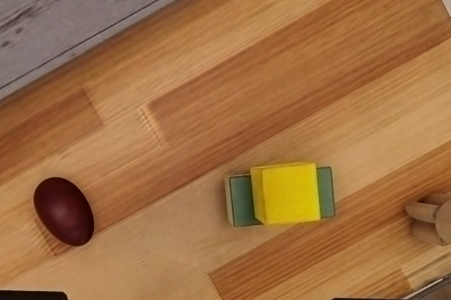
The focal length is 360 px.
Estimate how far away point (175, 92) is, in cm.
23.8
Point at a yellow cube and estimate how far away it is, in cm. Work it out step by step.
Pixel: (297, 200)
Opposite edges: (252, 197), (317, 190)
Size in pixels = √((317 - 252)² + (197 - 190)²) = 65 px
Real size ≈ 3.6 cm
Depth = focal length · real size / size in pixels = 360 · 3.6 / 65 = 19.9 cm
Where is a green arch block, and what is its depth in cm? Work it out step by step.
Pixel: (236, 192)
Opposite edges: (240, 174), (246, 226)
Size in pixels = √((246 - 240)² + (226 - 174)²) = 52 px
Real size ≈ 3.1 cm
Depth = focal length · real size / size in pixels = 360 · 3.1 / 52 = 21.5 cm
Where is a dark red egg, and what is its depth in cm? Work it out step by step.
Pixel: (77, 222)
Opposite edges: (43, 180), (86, 243)
Size in pixels = √((86 - 43)² + (243 - 180)²) = 76 px
Real size ≈ 4.9 cm
Depth = focal length · real size / size in pixels = 360 · 4.9 / 76 = 23.2 cm
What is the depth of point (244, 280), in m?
0.244
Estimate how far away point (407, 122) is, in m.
0.240
